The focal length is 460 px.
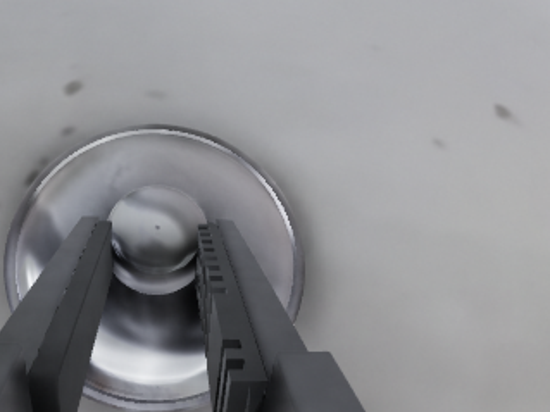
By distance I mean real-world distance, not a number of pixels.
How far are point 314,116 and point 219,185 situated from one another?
0.160 ft

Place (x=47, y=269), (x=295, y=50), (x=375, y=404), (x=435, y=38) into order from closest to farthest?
(x=47, y=269) < (x=375, y=404) < (x=295, y=50) < (x=435, y=38)

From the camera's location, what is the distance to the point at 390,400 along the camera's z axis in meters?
0.111

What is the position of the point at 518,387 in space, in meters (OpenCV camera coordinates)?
(0.078, 0.050, 0.123)

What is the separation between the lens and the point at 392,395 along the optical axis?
0.112 metres

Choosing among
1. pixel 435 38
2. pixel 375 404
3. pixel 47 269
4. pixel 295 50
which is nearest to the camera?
pixel 47 269

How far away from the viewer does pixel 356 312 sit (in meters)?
0.120

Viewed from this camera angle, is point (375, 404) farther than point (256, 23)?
No

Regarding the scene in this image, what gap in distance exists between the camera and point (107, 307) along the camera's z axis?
0.093 m

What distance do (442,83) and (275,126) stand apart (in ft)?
0.249

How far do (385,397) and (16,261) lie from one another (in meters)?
0.099

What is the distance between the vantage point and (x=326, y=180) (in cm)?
13.6

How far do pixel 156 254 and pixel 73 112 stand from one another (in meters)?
0.066

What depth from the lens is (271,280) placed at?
0.351 ft

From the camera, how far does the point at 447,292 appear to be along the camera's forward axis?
13.0 cm

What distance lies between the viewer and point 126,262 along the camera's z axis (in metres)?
0.086

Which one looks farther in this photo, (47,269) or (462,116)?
(462,116)

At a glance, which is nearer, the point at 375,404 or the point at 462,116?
the point at 375,404

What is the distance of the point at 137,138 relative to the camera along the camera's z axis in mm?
114

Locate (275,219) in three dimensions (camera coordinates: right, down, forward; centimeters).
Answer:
(0.0, 0.3, 11.5)

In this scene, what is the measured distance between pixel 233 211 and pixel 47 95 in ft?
0.234

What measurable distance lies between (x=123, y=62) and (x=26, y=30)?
4.1 cm

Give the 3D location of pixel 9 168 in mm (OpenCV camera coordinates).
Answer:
(-73, -12, 114)
